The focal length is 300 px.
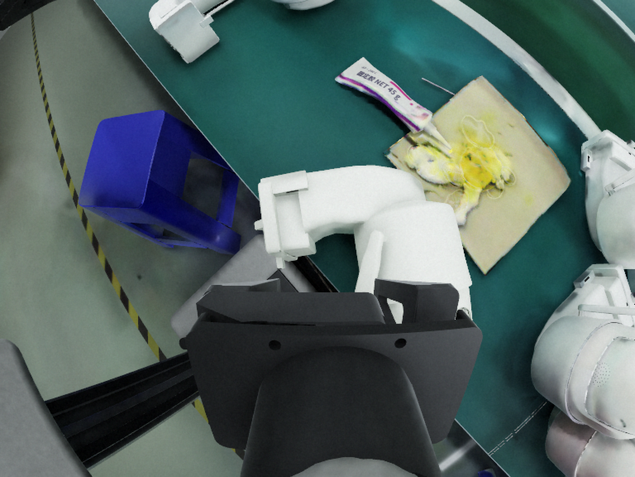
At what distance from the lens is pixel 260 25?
0.378 meters

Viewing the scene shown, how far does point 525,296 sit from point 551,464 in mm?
259

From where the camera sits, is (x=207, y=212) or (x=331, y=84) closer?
(x=331, y=84)

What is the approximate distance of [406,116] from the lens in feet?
0.996

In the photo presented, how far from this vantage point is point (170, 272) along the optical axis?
3.769ft

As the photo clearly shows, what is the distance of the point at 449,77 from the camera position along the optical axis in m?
0.333

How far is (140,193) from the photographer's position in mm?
630

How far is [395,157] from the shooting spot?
1.053 feet

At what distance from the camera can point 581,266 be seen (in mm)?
282

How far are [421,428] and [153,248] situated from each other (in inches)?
52.16

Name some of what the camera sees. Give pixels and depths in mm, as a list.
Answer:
- blue plastic stool (145, 173): 635 mm

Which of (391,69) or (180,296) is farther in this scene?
(180,296)

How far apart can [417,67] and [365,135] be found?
0.128 meters

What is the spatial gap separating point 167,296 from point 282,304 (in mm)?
1210

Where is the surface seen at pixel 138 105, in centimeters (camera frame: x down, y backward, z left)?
(-69.4, -130.0, 93.6)

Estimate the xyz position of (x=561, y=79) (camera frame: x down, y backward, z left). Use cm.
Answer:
(-25.0, -32.5, -38.6)

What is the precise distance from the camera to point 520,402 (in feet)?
0.887
